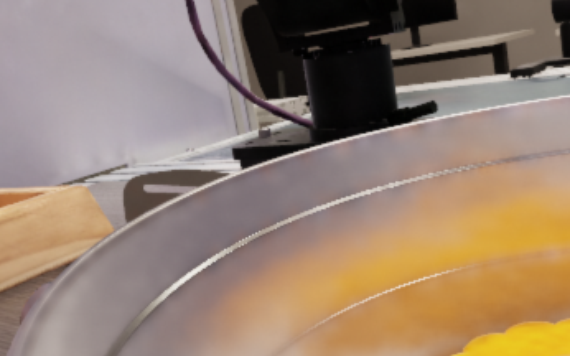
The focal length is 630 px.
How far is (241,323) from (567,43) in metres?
0.96

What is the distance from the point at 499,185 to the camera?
131 mm

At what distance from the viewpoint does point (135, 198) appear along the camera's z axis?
0.27 metres

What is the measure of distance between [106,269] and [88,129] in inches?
24.04

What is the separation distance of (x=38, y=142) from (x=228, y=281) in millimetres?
561

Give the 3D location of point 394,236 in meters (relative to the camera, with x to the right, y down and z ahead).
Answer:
(0.022, 0.012, 0.128)

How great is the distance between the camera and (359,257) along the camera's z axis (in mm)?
125

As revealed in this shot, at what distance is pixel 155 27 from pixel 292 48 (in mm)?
338

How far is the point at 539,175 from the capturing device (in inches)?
5.11

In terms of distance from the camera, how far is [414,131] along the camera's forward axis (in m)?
0.13

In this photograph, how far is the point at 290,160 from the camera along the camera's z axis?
115 millimetres

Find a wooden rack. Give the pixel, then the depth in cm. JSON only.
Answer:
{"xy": [0, 246], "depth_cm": 30.8}

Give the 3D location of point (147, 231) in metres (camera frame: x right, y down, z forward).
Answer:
(-0.019, 0.007, 0.087)

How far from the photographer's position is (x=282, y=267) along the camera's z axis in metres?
0.11

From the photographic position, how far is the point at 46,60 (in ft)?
2.04
